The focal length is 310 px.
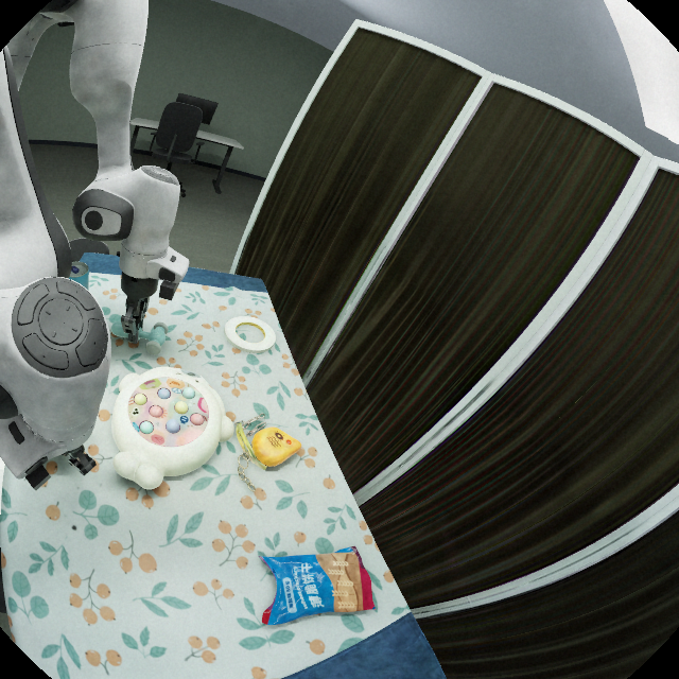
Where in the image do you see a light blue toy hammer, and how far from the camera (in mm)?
[151, 346], 534 mm

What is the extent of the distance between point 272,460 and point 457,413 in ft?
2.01

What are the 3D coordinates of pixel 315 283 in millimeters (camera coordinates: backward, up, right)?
(-1137, 209, -90)

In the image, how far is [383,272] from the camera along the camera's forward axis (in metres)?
1.02

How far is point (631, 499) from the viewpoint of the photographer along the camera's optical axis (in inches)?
12.64

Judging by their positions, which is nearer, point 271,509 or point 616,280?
point 271,509

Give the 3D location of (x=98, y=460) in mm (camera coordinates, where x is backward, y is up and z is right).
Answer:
(-345, -188, -374)

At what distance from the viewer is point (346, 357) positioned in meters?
1.17

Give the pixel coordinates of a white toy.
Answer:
(149, 412)

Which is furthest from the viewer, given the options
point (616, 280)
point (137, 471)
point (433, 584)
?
point (433, 584)

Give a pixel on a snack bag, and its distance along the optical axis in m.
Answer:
(325, 584), 0.344 m

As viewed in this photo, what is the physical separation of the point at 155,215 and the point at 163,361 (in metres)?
0.30

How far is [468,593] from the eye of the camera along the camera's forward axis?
1.783ft

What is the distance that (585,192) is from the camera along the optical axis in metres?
0.55

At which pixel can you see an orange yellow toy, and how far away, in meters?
[266, 439], 0.509 meters

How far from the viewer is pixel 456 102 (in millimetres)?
708

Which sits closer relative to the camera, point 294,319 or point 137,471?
point 137,471

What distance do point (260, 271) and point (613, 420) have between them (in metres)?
1.24

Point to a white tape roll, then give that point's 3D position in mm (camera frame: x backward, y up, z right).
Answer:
(270,334), at (-771, 12, -178)

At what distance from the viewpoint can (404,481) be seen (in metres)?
0.99

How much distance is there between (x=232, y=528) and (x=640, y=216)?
1.05 m

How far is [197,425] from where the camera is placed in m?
0.45
